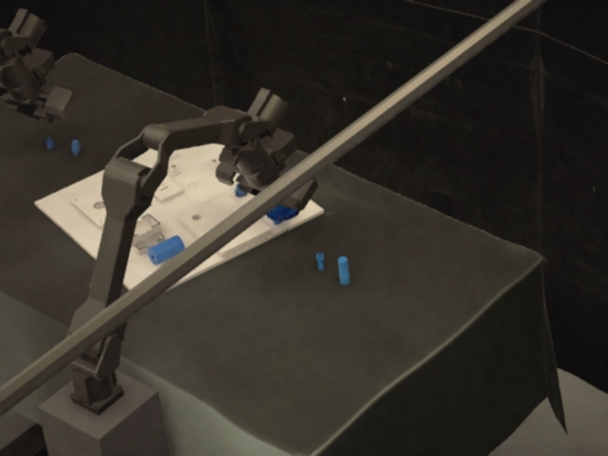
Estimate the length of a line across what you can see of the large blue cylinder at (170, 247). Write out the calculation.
Actual size: about 6.5 cm
Edge pixels: (150, 258), (183, 241)
Apparent size = sqrt((183 - 150)^2 + (258 - 241)^2) = 37 px
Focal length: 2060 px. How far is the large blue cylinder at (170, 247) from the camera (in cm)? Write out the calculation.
Depth = focal length * actual size / apparent size = 2060 * 6.5 / 37 = 361.9 cm
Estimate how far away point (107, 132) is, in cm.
398.6
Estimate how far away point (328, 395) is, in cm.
331.3
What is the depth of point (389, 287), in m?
3.521
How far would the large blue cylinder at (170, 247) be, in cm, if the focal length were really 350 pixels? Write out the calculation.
Depth = focal length * actual size / apparent size = 350 * 6.5 / 37 = 61.5 cm
